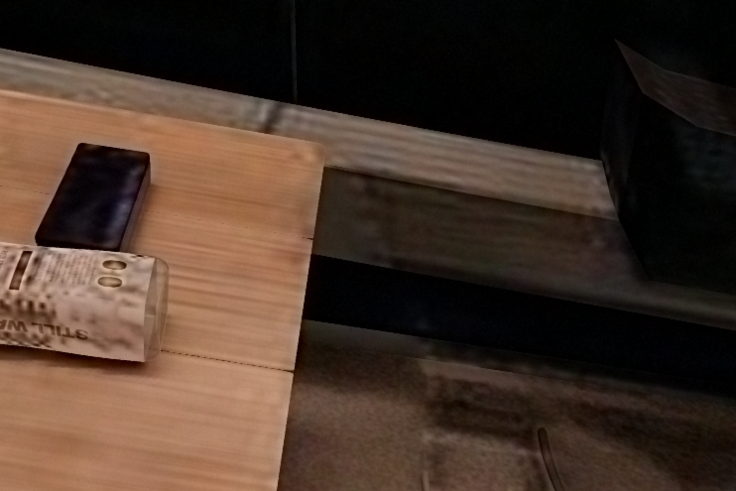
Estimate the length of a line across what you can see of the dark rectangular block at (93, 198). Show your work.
Physical span: about 6.5 cm
Edges: (57, 187), (139, 214)
Apparent span = sqrt((139 - 57)^2 + (214 - 187)^2) = 86 px
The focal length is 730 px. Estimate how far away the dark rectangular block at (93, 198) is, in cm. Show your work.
Distance = focal length * physical span / apparent span = 730 * 6.5 / 86 = 55.2 cm
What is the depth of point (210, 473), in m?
0.441
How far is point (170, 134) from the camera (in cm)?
68.7
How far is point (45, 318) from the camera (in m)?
0.457
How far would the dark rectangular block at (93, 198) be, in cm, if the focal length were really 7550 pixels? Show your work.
Distance = focal length * physical span / apparent span = 7550 * 6.5 / 86 = 570.6 cm
